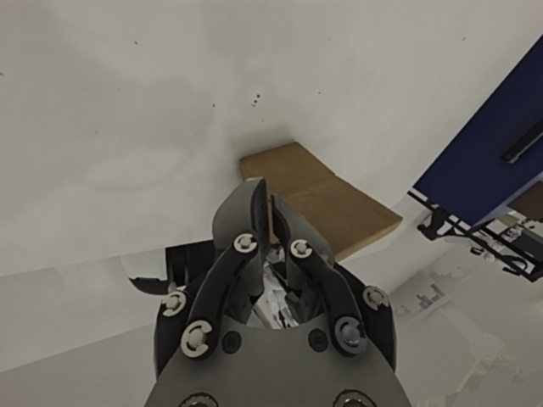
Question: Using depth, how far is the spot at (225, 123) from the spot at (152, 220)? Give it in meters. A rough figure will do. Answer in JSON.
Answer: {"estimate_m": 0.14}

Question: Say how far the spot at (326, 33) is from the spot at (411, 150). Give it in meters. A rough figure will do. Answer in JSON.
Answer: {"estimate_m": 0.33}

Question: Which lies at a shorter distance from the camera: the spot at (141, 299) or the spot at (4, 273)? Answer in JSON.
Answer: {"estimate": "spot at (4, 273)"}

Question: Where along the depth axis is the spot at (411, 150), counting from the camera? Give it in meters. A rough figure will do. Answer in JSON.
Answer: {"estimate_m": 0.41}

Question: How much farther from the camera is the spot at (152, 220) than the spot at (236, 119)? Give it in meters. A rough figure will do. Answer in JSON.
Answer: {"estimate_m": 0.03}

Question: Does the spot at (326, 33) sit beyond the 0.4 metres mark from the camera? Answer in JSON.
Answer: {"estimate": false}

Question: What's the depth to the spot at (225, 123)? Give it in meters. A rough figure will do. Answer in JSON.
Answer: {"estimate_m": 0.20}

